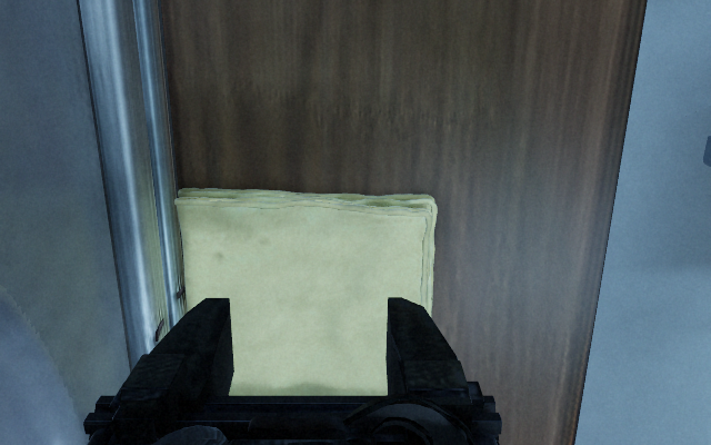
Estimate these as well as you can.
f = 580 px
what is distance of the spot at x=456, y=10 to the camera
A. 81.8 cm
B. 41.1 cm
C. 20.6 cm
C.

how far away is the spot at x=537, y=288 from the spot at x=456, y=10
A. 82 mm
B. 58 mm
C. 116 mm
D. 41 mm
C.

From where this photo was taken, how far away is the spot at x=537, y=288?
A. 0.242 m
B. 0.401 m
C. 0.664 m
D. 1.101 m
A.

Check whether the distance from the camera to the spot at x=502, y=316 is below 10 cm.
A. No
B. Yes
A.

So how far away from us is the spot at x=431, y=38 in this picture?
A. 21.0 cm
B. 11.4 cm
A.

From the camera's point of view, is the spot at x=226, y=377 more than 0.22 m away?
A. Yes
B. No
B.

